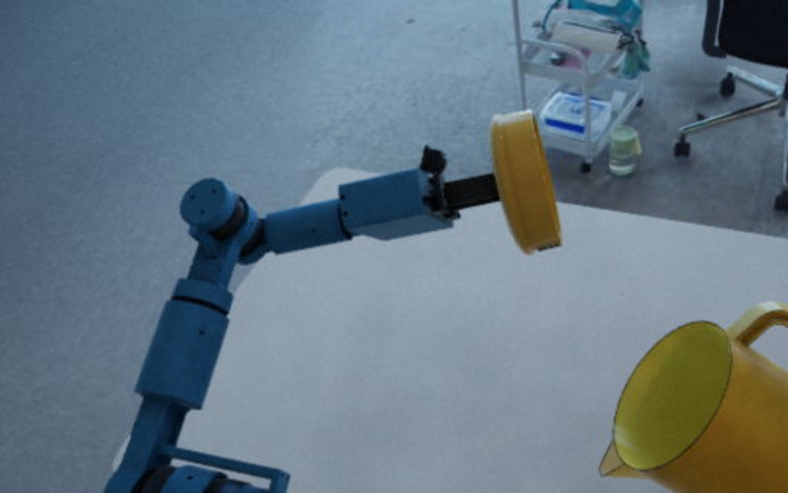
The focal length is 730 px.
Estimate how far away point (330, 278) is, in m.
1.24
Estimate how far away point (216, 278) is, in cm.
74.7
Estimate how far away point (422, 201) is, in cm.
69.7
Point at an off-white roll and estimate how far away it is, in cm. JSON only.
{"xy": [601, 40], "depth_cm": 224.5}
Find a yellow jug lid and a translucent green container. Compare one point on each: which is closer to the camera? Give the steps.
Yellow jug lid: pixel (524, 165), depth: about 67.0 cm
Translucent green container: pixel (622, 145), depth: about 226.0 cm
Compare the depths: 67.0 < 226.0
Closer: yellow jug lid
